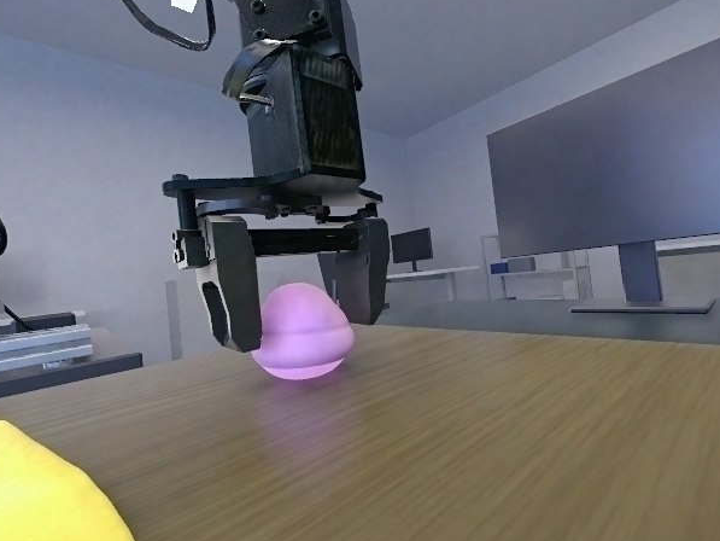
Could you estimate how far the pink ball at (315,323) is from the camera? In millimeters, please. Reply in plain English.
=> About 137 mm from the camera.
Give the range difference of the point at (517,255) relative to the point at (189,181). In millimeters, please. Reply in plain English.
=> Looks like 725 mm.
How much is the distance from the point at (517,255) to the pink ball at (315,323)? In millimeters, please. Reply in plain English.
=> Straight line: 823 mm.
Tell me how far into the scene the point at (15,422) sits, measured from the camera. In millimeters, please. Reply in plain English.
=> 137 mm, roughly.
